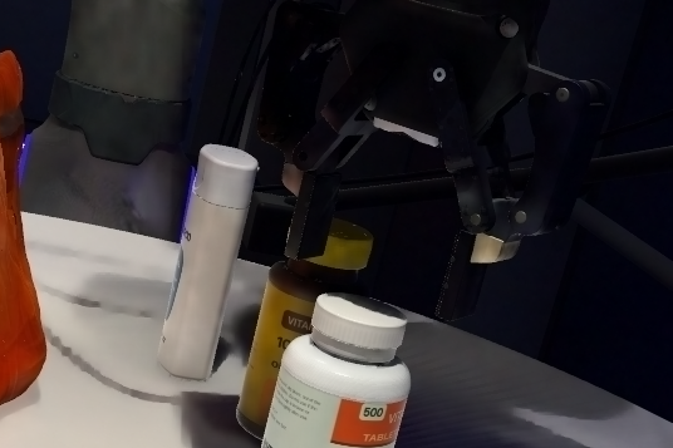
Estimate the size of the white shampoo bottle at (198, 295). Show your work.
True size ~ 9.5 cm
Opposite edges: (180, 377), (219, 204)
Size in pixels = sqrt((219 - 180)**2 + (377 - 204)**2) = 177 px
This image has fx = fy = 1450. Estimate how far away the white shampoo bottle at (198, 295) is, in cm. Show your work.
Distance = focal length * true size / size in pixels = 1450 * 9.5 / 177 = 77.8 cm
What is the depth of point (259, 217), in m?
1.55
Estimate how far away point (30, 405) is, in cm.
68.9
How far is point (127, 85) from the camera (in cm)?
117.0
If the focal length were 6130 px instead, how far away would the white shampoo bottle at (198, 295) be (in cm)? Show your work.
Distance = focal length * true size / size in pixels = 6130 * 9.5 / 177 = 329.0 cm
